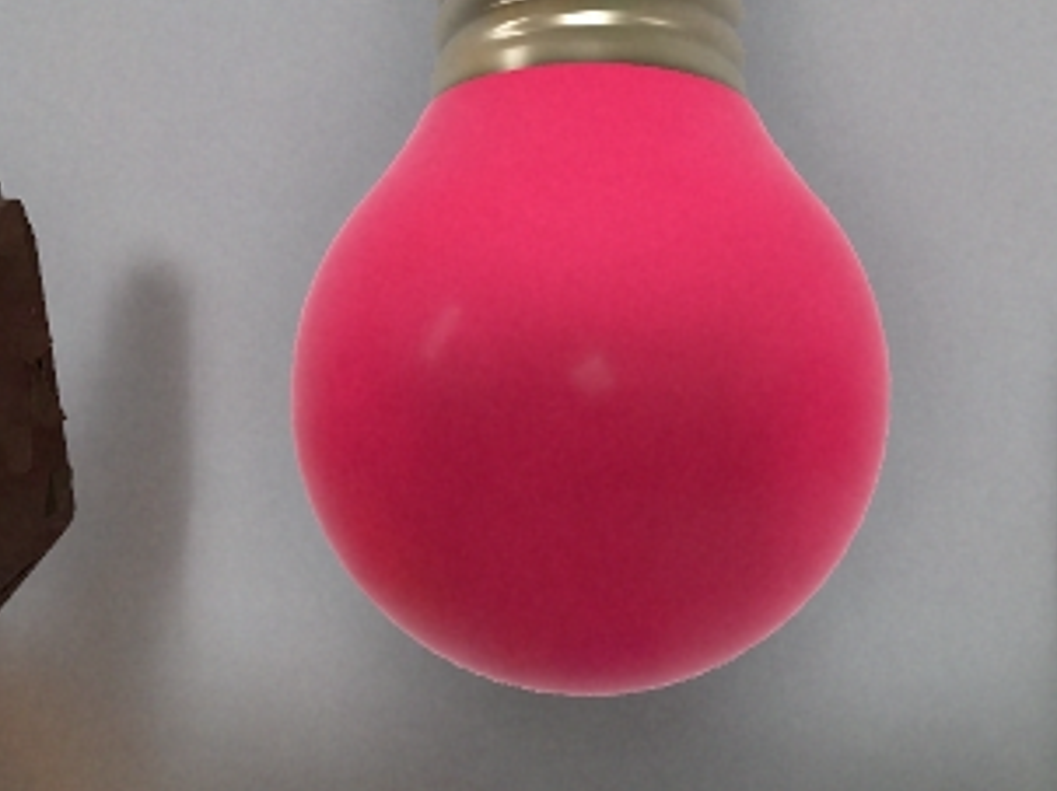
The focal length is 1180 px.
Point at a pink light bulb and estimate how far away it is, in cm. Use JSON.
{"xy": [705, 348], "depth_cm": 6.8}
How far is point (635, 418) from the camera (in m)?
0.07
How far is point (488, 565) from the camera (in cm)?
6.9
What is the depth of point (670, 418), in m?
0.07
